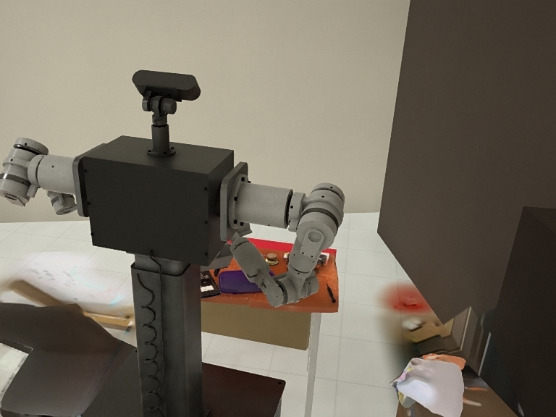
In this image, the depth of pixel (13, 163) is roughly 1.31 m.
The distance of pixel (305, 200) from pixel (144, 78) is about 0.46 m.
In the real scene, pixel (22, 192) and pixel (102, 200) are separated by 0.25 m, point to point.
